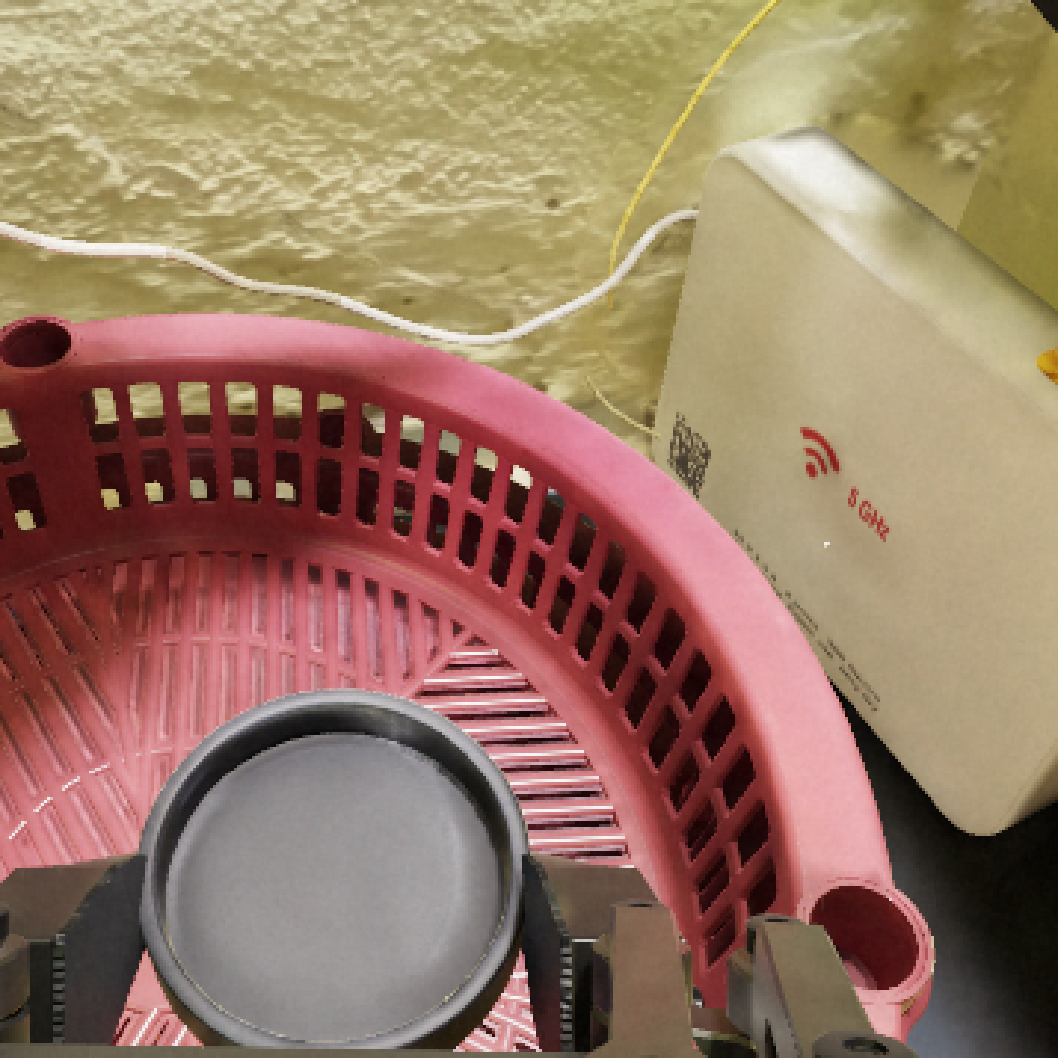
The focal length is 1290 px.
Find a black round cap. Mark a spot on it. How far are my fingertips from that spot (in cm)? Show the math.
Where the fingertips would meet: at (338, 869), depth ~ 19.5 cm
Black round cap: at (407, 860), depth ~ 18.8 cm
Forward = object depth - fingertip depth = 18.8 - 19.5 = -0.7 cm
Right of the fingertips ~ 1.0 cm
Down from the fingertips ~ -0.4 cm
Straight-line distance = sqrt(forward**2 + right**2 + down**2) = sqrt((-0.7)**2 + 1.0**2 + (-0.4)**2) = 1.3 cm
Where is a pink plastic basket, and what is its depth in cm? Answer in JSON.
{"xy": [81, 757], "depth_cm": 34.0}
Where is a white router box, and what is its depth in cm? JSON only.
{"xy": [1000, 531], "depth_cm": 38.2}
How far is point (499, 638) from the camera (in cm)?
36.7
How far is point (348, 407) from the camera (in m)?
0.359
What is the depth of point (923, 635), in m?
0.430
